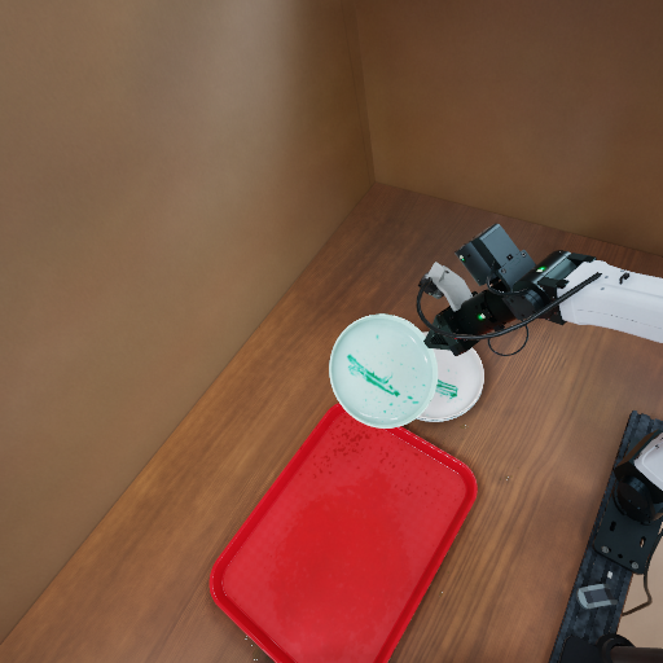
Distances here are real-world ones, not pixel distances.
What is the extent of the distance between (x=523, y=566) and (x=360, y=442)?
12.67 inches

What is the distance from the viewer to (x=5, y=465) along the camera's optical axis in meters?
0.67

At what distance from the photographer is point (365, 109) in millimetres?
1117

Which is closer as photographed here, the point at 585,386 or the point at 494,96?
the point at 585,386

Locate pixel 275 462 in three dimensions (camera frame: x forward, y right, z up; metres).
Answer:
(0.872, -0.105, -0.245)

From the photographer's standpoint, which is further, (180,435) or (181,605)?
(180,435)

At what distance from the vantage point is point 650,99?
790 millimetres

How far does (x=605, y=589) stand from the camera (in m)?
0.65

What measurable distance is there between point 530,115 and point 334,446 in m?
0.75

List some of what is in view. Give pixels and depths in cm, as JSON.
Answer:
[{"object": "red tray", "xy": [356, 592], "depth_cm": 72.5}, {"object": "plate", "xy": [396, 356], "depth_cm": 78.2}]

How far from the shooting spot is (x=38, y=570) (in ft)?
2.57

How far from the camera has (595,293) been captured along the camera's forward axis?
490 mm

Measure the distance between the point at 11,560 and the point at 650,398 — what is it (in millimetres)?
1095

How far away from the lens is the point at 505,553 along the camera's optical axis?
0.72 m

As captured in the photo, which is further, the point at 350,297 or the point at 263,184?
the point at 350,297

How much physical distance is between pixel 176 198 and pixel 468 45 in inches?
24.51

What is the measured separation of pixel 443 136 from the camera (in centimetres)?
106.1

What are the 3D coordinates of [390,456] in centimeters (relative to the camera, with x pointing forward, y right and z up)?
(83.8, 10.6, -22.4)
